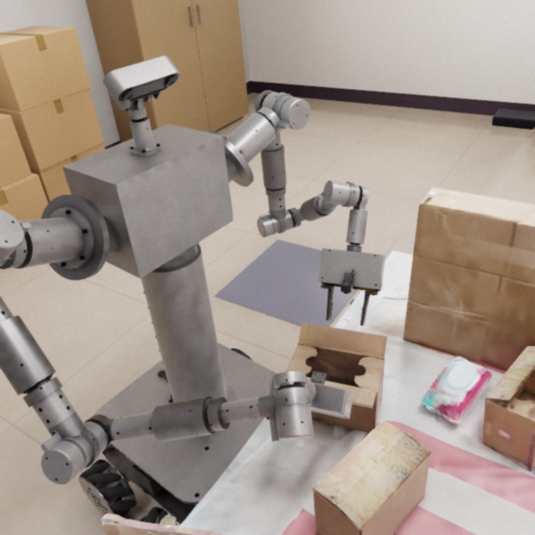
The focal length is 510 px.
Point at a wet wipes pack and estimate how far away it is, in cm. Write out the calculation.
Pixel: (446, 387)
Edge pixels: (438, 414), (474, 363)
Apparent size = sqrt((474 - 438)^2 + (414 - 363)^2) = 62 px
Physical size ≈ 15.3 cm
Depth = focal length * physical size / apparent size = 510 * 15.3 / 62 = 125.9 cm
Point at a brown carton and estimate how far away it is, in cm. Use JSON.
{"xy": [397, 472], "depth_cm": 93.3}
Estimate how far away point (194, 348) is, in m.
1.305
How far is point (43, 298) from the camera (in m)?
2.616
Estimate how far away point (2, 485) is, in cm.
171.7
